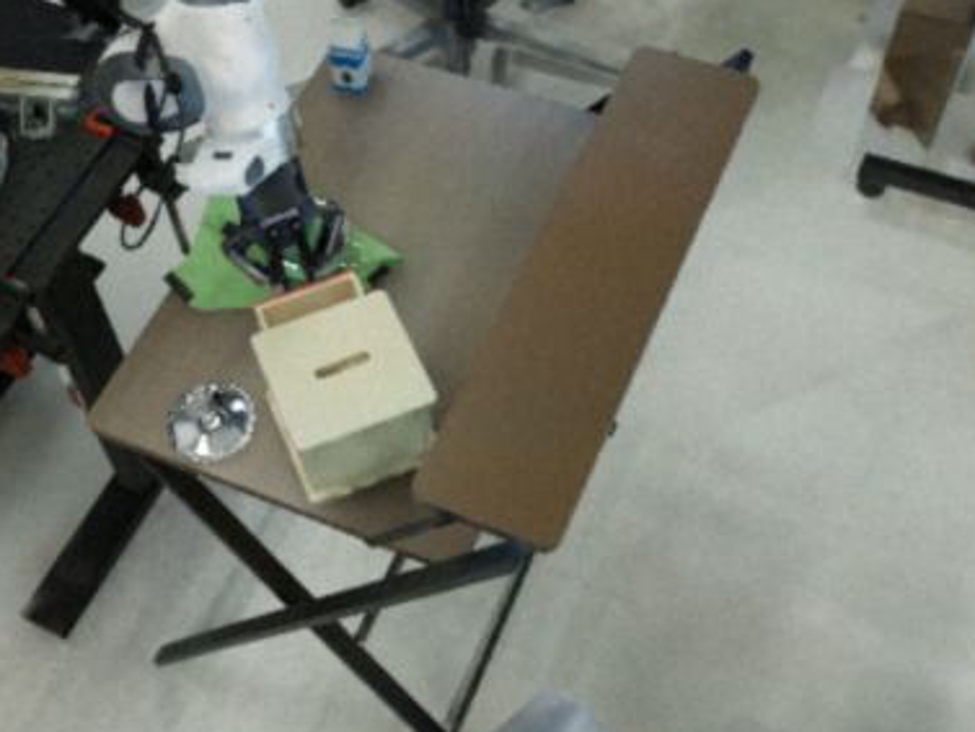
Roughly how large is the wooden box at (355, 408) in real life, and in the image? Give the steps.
True size ≈ 22.1 cm
Edge pixels: (308, 284), (383, 481)
Size in the image = √((383 - 308)² + (481 - 284)²) = 211 px
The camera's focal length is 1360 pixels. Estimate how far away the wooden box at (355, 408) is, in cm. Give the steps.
Depth = focal length · true size / size in the image = 1360 · 22.1 / 211 = 142.4 cm
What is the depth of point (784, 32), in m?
2.69
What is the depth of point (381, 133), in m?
1.67
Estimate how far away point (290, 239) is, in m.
1.42
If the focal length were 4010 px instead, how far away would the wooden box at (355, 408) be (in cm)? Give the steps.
Depth = focal length · true size / size in the image = 4010 · 22.1 / 211 = 420.0 cm
